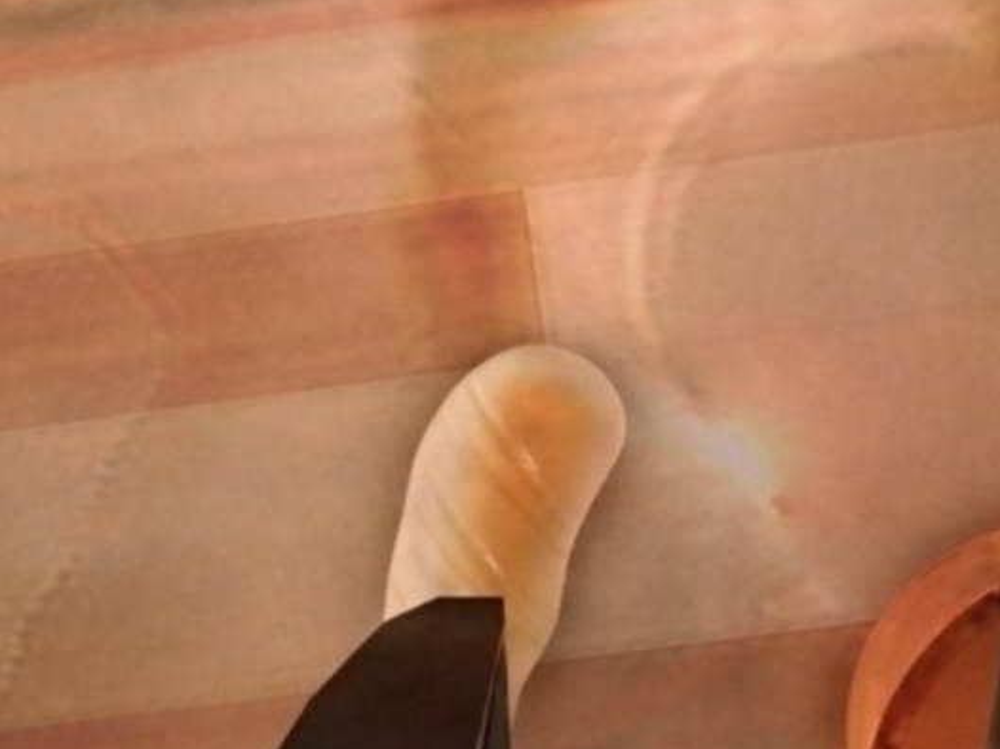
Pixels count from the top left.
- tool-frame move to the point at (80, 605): left by 4.7 inches; down by 1.2 inches; forward by 3.5 inches
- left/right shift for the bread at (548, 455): left by 1.0 inches
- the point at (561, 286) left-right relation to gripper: left
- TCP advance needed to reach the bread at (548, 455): 2.7 inches
